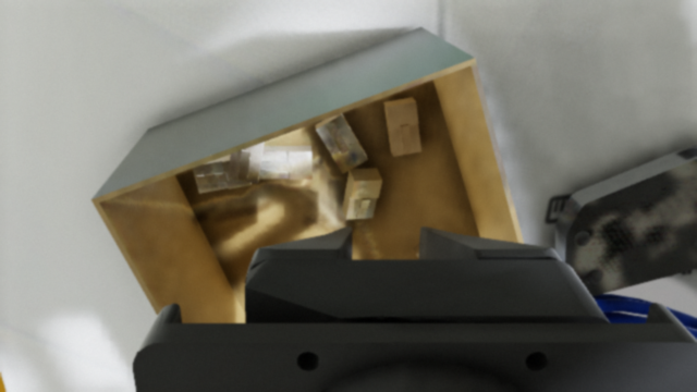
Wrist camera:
[request] What's the depth of the small tan block @ (365, 185) in this frame (cm)? Answer in a sentence.
[reply] I'd say 23.8 cm.
[request] What's the depth to point (379, 381) (cm)? Tell me briefly.
[reply] Maybe 10.2 cm.
[request] how far away is the small tan block @ (365, 185) from the small smudged block @ (341, 146)
I need it in cm. Tell me briefly.
[reply] Close to 1.8 cm.
[request] Depth reading at the small smudged block @ (341, 146) (cm)? Tell me briefly.
[reply] Somewhere near 23.6 cm.
[request] camera to point (271, 185) distance pls
I need it in cm. Tell me briefly.
[reply] Looks like 25.0 cm.
[request] Does point (109, 123) appear deeper in the image than point (468, 270)?
[reply] yes
[request] Of the two, point (450, 90) and point (368, 252), which one is farther back? Tell me briefly.
[reply] Looks like point (368, 252).
